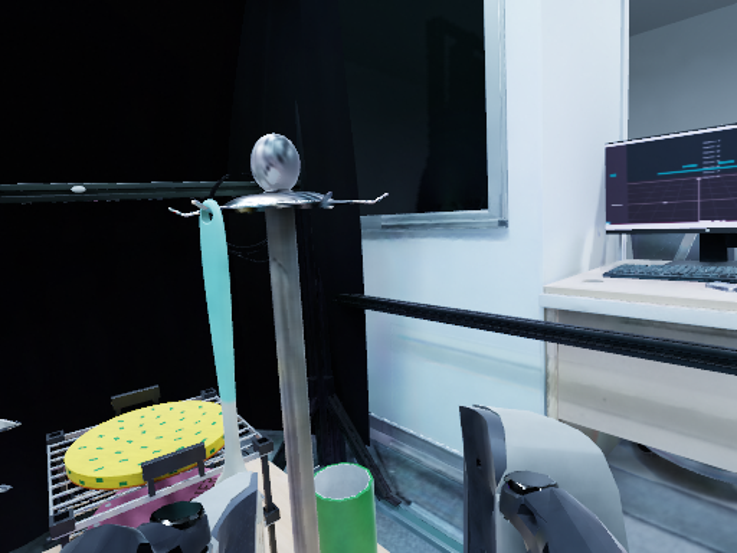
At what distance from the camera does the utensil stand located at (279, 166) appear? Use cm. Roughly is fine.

I'd say 26 centimeters.

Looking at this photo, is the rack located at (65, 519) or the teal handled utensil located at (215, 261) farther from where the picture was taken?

The farther one is the rack.

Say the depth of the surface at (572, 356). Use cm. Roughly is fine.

It's 128 centimeters away.

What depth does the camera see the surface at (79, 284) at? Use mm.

It's roughly 1333 millimeters from the lens.

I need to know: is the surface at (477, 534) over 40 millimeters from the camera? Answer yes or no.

Yes.

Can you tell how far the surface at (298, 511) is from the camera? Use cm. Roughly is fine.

29 centimeters, roughly.

